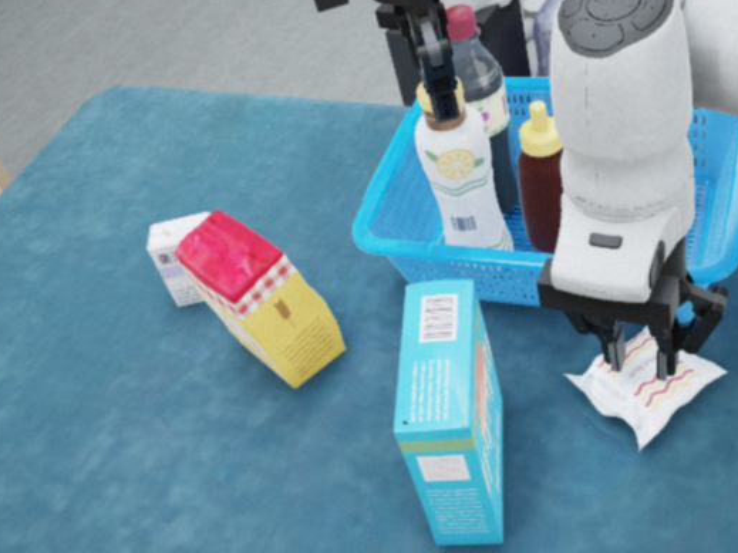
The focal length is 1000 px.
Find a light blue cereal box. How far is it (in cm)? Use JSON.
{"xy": [435, 441], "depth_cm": 70.3}
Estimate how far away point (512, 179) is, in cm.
103.4
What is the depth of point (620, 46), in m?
0.579
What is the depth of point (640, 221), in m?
0.654
